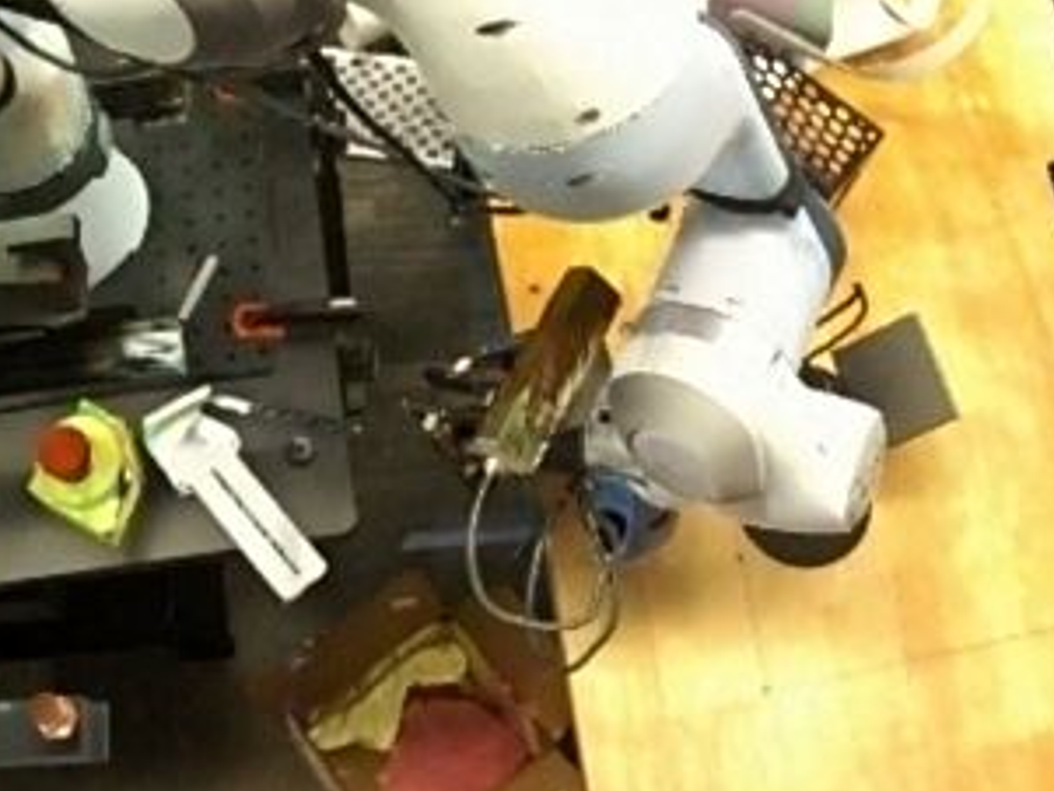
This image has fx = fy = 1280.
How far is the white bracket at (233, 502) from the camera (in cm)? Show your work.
Actual size ≈ 17.4 cm
Opposite edges: (171, 406), (295, 598)
Size in the image = √((295 - 171)² + (598 - 406)²) = 229 px
Distance from the camera = focal length × actual size / size in the image = 1280 × 17.4 / 229 = 97.3 cm
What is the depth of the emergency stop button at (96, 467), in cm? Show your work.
Actual size ≈ 8.6 cm
Opposite edges: (70, 521), (122, 416)
Size in the image = √((122 - 70)² + (521 - 416)²) = 117 px
Distance from the camera = focal length × actual size / size in the image = 1280 × 8.6 / 117 = 94.1 cm
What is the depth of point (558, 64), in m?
0.423
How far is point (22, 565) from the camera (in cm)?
93.3
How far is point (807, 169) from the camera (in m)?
0.890
